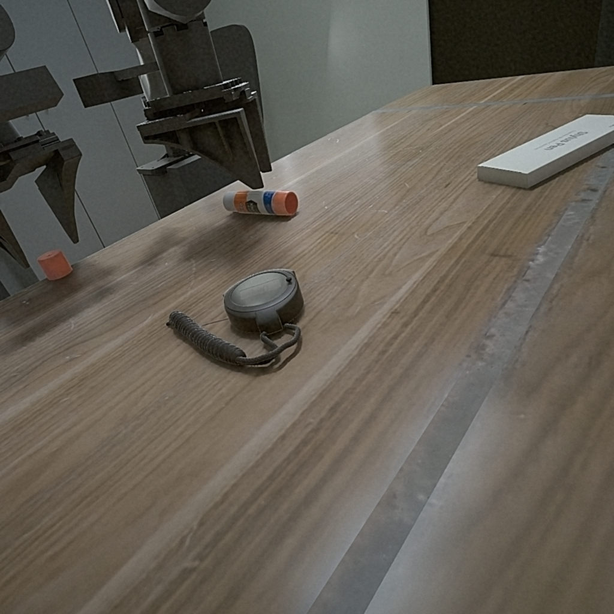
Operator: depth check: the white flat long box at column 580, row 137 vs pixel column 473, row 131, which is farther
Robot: Pixel column 473, row 131 is the more distant one.
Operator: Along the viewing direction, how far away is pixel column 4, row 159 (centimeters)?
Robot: Roughly 39.0 cm.
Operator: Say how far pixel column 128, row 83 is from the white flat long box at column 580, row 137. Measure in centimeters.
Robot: ~48.1 cm
